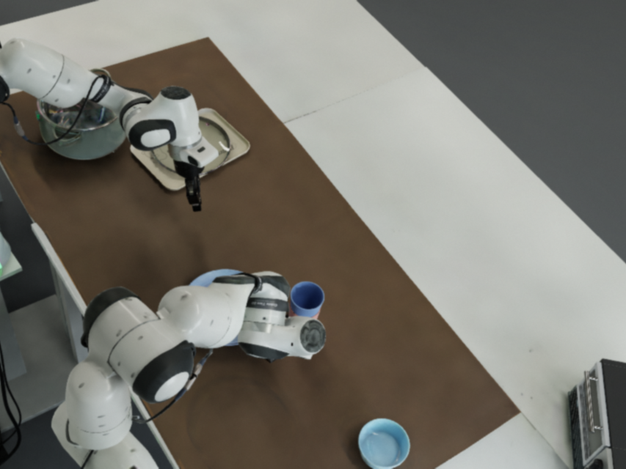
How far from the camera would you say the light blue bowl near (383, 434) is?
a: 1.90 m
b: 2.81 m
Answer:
a
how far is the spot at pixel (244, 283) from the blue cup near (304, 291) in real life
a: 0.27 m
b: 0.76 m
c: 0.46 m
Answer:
c
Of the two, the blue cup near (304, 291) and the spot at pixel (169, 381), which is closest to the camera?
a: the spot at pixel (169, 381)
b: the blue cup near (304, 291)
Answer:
a
